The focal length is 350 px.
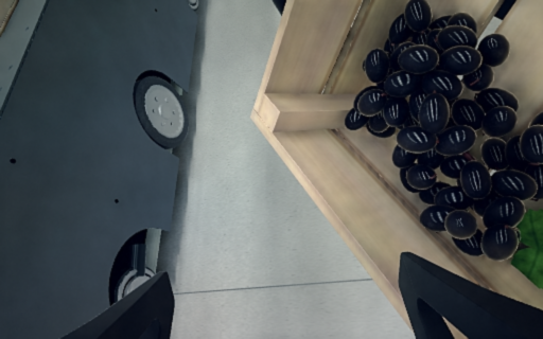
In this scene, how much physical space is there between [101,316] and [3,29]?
911mm

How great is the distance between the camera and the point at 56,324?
58.1cm

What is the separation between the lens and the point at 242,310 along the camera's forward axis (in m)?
0.745

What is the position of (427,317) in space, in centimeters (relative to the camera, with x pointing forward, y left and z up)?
(10.0, -4.5, -4.3)

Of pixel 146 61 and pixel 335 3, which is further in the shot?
pixel 146 61

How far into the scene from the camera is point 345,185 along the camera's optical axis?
0.250 m

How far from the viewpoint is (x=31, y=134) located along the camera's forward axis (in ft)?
1.997

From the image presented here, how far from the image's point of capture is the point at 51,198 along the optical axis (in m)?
0.617

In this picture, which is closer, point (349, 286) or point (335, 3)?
point (335, 3)

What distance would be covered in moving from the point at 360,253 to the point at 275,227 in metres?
0.586

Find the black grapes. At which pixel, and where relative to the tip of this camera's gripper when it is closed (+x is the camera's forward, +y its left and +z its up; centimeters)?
(432, 43), offset (13.6, -11.3, 12.8)

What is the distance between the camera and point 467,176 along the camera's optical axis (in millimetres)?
223

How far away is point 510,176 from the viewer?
0.211 m

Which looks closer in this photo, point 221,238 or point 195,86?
point 221,238

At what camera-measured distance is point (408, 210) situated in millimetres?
260

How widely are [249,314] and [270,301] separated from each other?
0.183ft

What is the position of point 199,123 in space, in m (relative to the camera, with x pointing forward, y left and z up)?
(1.052, 0.218, 0.141)

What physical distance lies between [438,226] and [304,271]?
51.9cm
